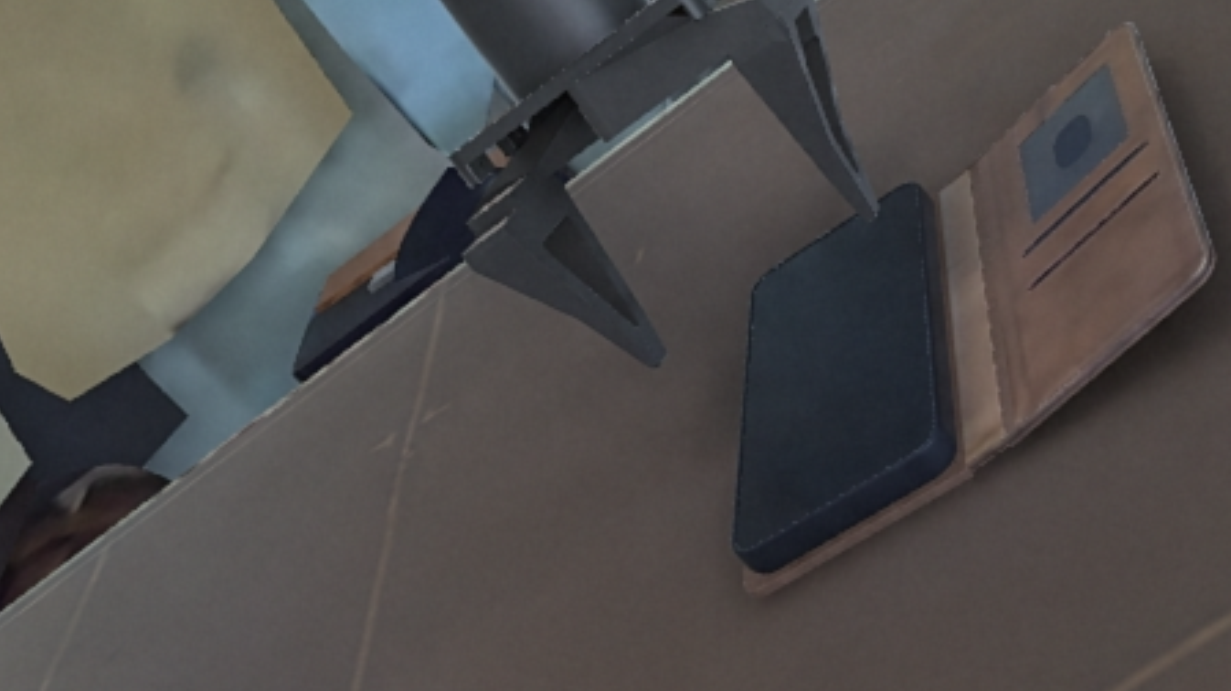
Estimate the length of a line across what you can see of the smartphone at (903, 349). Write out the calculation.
Physical size ≈ 17.5 cm
Endpoints: (737, 466), (1181, 155)
Size in pixels = √((1181 - 737)² + (466 - 155)²) = 542 px
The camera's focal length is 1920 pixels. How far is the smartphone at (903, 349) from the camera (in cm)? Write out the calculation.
Distance from the camera = focal length · physical size / size in pixels = 1920 · 17.5 / 542 = 62.0 cm
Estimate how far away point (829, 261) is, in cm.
70.3
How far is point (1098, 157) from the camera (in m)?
0.624
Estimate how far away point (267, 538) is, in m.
0.923
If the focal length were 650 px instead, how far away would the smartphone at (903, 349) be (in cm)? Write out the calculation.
Distance from the camera = focal length · physical size / size in pixels = 650 · 17.5 / 542 = 21.0 cm
